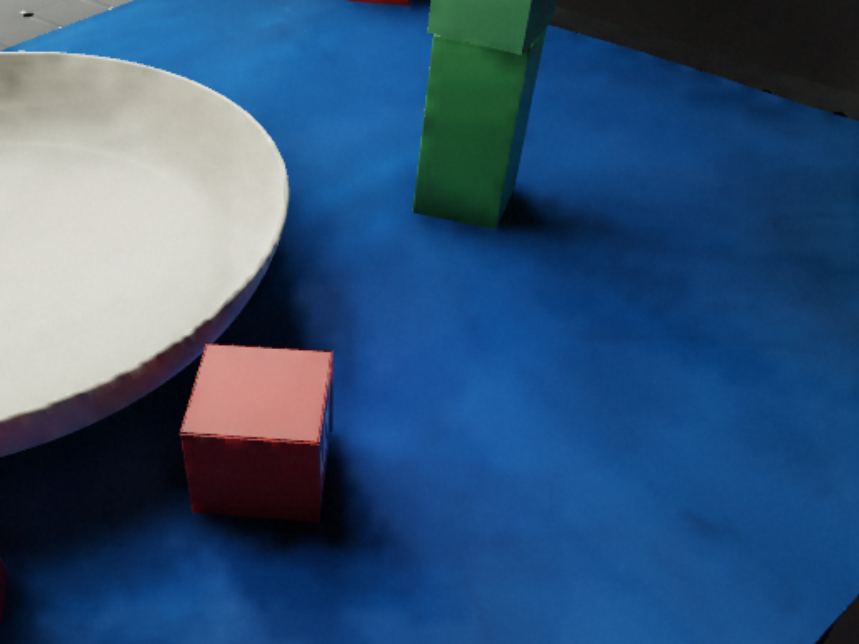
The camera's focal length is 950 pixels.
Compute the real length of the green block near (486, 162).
around 57 mm
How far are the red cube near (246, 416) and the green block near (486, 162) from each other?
around 133 mm
